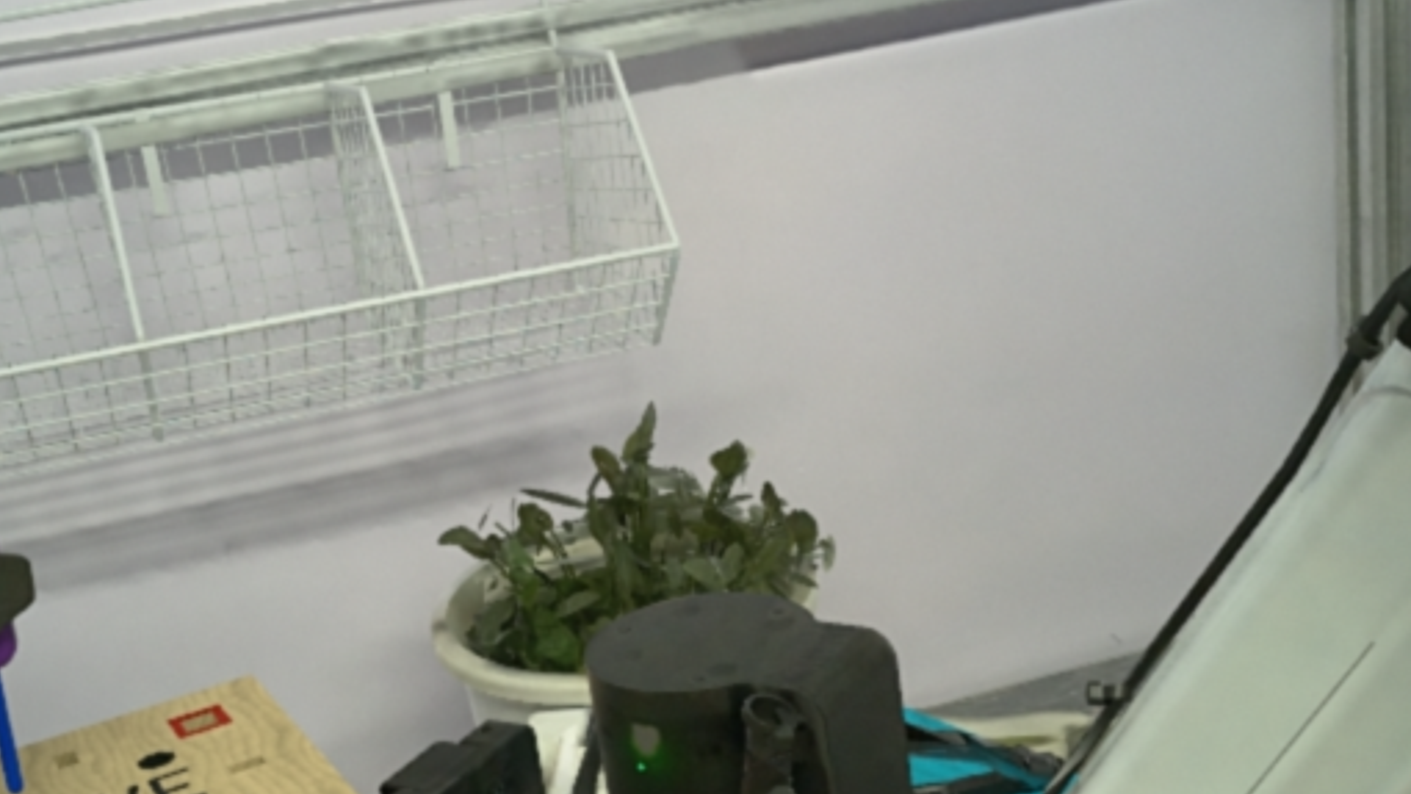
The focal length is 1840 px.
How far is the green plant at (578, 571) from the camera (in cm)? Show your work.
Physical size: about 16.2 cm
Edge pixels: (431, 634), (774, 490)
Size in the image = sqrt((774 - 431)^2 + (634 - 490)^2) = 372 px
Distance from the camera = focal length * physical size / size in the image = 1840 * 16.2 / 372 = 80.1 cm
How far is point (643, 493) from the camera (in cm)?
77.9
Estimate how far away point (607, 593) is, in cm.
80.1
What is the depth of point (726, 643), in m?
0.439
